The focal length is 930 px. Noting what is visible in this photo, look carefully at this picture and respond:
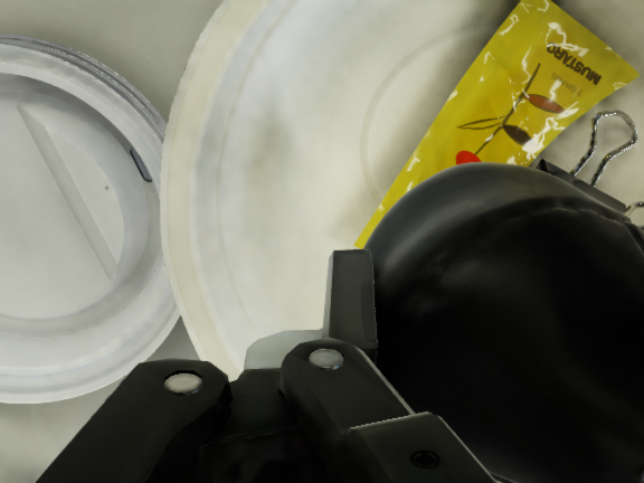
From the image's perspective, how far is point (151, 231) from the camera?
0.788 ft

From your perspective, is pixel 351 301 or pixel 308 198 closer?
pixel 351 301

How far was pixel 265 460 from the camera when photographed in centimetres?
11.8

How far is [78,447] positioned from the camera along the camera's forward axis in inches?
4.06

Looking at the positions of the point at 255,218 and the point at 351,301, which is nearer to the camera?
the point at 351,301

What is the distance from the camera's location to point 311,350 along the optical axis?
12.3cm

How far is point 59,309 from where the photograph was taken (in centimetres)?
24.7

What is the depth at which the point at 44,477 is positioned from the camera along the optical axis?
0.098 metres

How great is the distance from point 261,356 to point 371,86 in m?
0.120

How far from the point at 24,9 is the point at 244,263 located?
8.6cm

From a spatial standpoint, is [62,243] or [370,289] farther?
[62,243]

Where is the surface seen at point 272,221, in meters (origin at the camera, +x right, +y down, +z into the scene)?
(-0.012, -0.005, 0.230)

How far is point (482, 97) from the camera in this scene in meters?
0.228

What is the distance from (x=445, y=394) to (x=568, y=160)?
0.385 feet

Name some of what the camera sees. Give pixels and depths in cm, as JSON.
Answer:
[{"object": "black binder clip", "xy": [615, 202], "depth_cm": 24.3}]

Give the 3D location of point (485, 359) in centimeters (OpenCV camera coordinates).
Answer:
(2.5, 1.8, 14.1)

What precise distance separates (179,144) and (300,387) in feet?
0.282

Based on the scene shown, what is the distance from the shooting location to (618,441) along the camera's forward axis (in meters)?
0.140
